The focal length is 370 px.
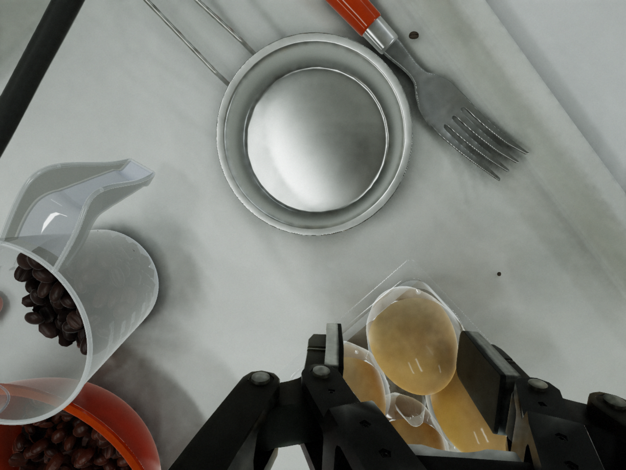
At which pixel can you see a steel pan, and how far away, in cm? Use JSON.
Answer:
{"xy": [299, 164], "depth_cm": 21.5}

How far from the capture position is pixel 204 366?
0.243m

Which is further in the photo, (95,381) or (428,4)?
(95,381)

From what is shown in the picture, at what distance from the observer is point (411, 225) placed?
0.219m

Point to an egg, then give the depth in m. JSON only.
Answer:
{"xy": [407, 326], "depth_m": 0.171}

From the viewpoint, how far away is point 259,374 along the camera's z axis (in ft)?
0.359

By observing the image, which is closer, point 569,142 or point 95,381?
point 569,142

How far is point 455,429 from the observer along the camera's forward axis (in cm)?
17.5

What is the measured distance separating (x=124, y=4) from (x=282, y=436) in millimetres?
236

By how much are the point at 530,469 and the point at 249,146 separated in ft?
0.621

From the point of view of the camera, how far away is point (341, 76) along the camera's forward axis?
20.5cm

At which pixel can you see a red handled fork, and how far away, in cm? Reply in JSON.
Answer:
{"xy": [440, 105], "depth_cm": 20.3}

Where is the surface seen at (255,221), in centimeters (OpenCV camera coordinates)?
(-3.6, -0.8, 22.4)

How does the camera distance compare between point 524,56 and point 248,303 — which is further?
point 248,303

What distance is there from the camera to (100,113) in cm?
21.8

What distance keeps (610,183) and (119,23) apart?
0.910 feet

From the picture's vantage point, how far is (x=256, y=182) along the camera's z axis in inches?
8.55

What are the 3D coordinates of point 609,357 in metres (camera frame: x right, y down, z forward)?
(0.182, 0.075, 0.225)

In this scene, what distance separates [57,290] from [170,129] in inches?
4.24

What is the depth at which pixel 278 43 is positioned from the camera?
0.180m
